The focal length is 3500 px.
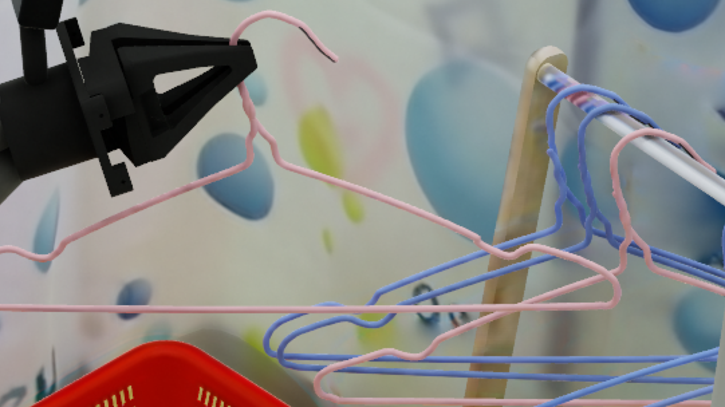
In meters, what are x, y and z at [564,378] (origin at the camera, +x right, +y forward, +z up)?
(0.125, 2.165, -0.108)

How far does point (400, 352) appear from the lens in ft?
7.038

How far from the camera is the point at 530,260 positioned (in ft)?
6.949

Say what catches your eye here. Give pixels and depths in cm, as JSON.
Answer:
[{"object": "red plastic basket", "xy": [158, 406], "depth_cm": 243.1}, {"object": "pink hanger", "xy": [363, 359], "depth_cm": 215.0}, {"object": "blue hanger", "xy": [630, 111], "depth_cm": 204.9}]

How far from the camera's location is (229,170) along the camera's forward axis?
2.017 m

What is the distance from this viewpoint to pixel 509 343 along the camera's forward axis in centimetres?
221.0

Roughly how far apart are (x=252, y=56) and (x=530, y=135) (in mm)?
223

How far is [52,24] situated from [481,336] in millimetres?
413

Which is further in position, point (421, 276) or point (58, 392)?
point (58, 392)

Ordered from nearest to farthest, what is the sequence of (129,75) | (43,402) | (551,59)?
1. (129,75)
2. (551,59)
3. (43,402)

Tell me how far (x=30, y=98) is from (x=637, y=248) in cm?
40.3

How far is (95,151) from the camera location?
195.9cm

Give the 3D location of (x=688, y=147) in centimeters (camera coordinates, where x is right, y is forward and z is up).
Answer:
(18.9, 203.1, 3.2)

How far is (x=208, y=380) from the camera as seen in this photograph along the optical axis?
7.885ft

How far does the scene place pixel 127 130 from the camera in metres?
1.955

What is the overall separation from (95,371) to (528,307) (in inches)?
17.72

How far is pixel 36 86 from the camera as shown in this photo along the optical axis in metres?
1.949

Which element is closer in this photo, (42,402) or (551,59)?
(551,59)
